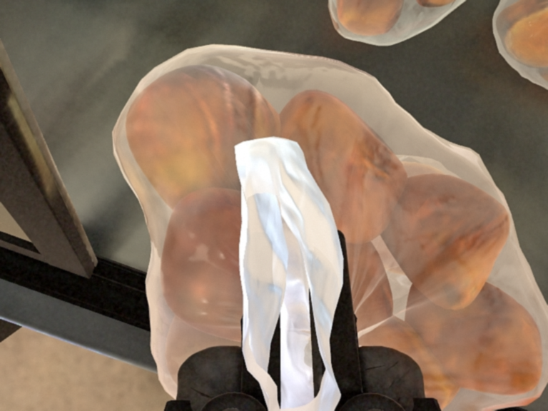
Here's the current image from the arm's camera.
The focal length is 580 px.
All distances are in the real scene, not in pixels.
Q: How far is pixel [87, 275] located from pixel [73, 252]? Tell me briefly.
A: Approximately 2.5 inches.
Q: depth check: pixel [219, 367] vs pixel [33, 254], which is farther
Tell me briefly.
A: I think pixel [33, 254].
Q: what depth is pixel [225, 355] at
Tell me briefly.
A: I'd say 4.1 inches.
Q: Is pixel [21, 175] located more distant from the camera compared to pixel [73, 252]? Write 1 for yes and 0 for no.
A: 0
Q: Where along the depth axis is pixel [87, 275], counting from the camera? Tell me briefly.
A: Approximately 16.4 inches.
Q: Could you estimate how far pixel [378, 384] is from the camera? Tell me briefly.
A: It's about 3.9 inches away.
Q: I'm wondering how far pixel [225, 355] is from pixel [219, 367]. Tell me briefly.
A: Estimated: 0.1 inches.
